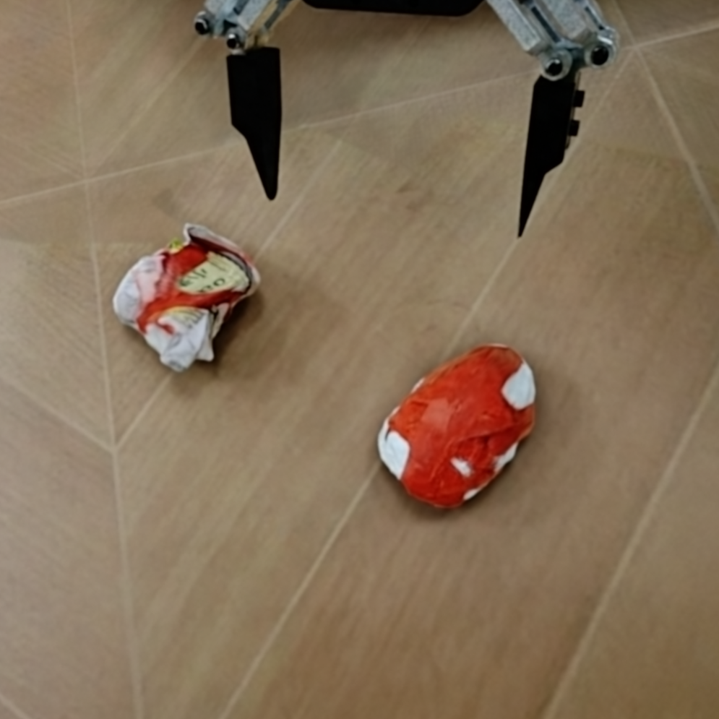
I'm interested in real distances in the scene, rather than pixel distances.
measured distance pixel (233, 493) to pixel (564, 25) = 31.1 cm
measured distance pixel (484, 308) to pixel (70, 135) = 32.7 cm
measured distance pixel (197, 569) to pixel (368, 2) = 31.3 cm
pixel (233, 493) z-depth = 43.8 cm
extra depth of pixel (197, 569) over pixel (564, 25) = 20.2 cm
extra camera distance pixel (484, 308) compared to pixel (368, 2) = 22.3 cm
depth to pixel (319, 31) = 55.2 cm
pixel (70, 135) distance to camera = 53.6 cm
